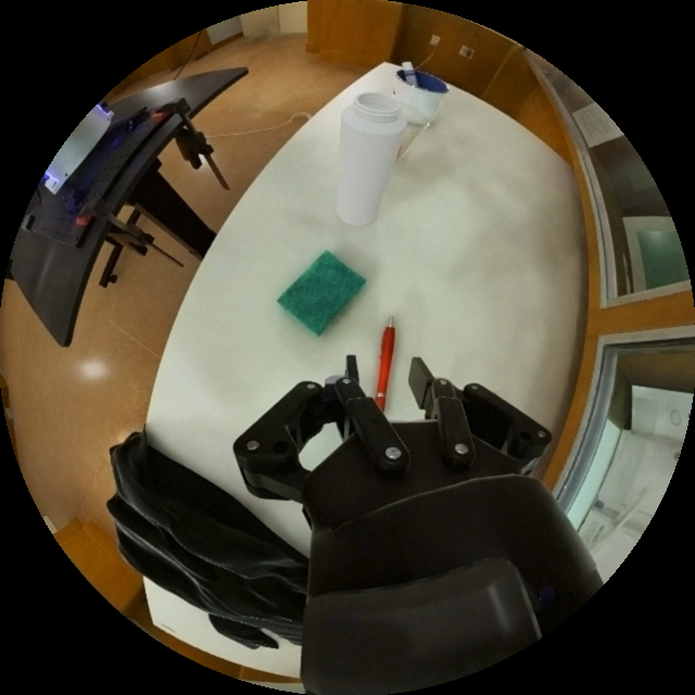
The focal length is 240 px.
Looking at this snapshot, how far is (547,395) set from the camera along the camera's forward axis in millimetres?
286

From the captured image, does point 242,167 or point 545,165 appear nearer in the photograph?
point 545,165

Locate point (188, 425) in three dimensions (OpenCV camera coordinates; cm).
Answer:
(-20.4, 10.0, 25.2)

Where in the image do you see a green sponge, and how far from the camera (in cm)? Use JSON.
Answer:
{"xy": [320, 285], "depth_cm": 24.9}

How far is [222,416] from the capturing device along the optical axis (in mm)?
256

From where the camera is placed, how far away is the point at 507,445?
8.5cm

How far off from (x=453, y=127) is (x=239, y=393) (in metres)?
0.593

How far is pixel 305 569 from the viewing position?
215mm

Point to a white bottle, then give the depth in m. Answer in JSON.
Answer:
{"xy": [369, 161], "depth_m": 0.158}

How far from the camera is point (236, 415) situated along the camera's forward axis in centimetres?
25.7

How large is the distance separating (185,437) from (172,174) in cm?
167.8

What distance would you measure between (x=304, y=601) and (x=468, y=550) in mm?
416

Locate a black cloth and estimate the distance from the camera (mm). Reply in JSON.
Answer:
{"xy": [254, 582], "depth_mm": 204}

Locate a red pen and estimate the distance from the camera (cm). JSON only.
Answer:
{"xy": [386, 362], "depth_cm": 25.8}

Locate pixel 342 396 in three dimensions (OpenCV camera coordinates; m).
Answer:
(-0.002, 0.023, 0.111)

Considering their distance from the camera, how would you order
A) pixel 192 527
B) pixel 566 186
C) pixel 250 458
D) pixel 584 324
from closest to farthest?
pixel 250 458 → pixel 192 527 → pixel 584 324 → pixel 566 186

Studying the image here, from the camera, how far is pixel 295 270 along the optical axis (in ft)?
0.882

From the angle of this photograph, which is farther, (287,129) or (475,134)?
(287,129)

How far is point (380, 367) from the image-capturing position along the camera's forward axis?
0.262m

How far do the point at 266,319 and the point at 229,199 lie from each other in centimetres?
114.9

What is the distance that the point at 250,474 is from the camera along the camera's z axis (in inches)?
2.90
